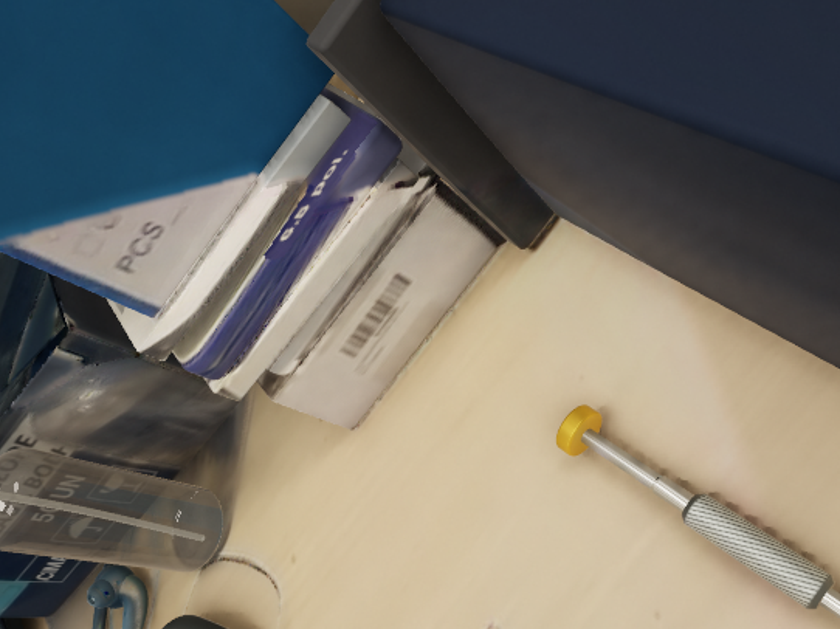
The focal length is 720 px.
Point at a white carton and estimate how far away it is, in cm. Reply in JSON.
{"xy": [389, 307], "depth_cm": 27.9}
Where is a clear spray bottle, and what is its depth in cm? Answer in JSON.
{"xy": [17, 516], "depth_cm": 26.3}
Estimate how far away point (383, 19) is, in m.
0.20
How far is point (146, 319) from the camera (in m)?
0.25
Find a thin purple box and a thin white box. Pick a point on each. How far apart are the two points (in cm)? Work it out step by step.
Thin purple box: at (236, 312), depth ≈ 24.1 cm
Thin white box: at (332, 264), depth ≈ 25.2 cm
Difference in the image plane ≈ 3.6 cm
Depth difference = 25.2 - 24.1 = 1.1 cm
Distance = √(difference in the image plane² + depth difference²) = √(3.6² + 1.1²) = 3.8 cm
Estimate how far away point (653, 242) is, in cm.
21.7
